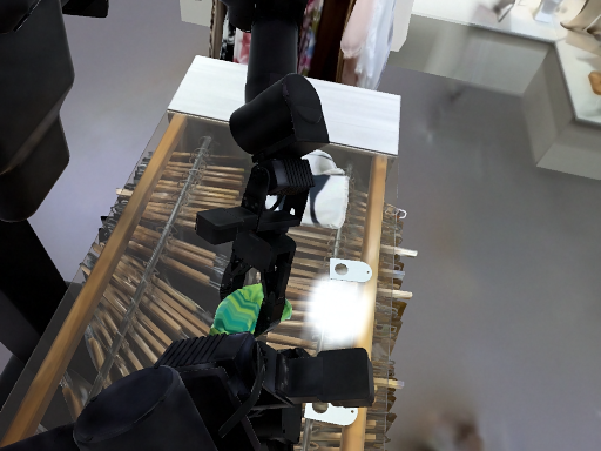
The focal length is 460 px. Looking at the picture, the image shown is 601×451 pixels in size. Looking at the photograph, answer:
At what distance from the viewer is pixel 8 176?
0.65 meters

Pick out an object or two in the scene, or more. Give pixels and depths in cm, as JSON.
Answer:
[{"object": "white tag", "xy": [356, 270], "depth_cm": 94.1}]

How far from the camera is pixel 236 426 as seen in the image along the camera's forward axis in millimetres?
373

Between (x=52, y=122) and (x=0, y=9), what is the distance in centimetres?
29.7

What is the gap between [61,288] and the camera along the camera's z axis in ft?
4.02

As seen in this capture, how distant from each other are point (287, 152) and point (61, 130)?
0.40 metres

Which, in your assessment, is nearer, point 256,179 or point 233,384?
point 233,384

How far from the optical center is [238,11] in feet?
2.49

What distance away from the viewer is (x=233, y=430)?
1.231 feet

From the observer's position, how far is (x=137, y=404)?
0.31 meters

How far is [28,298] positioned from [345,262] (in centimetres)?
75.5

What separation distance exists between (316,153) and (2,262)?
72.0cm

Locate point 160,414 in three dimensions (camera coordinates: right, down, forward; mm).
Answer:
(-90, 121, 293)

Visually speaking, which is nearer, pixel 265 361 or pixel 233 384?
pixel 233 384

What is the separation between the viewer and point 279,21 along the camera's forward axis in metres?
0.71

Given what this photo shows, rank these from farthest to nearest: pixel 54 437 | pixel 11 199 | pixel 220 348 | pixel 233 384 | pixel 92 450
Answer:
pixel 11 199
pixel 220 348
pixel 233 384
pixel 54 437
pixel 92 450

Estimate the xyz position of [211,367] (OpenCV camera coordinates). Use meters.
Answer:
(-0.072, 0.115, 0.370)

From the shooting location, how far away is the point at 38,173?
0.72 metres
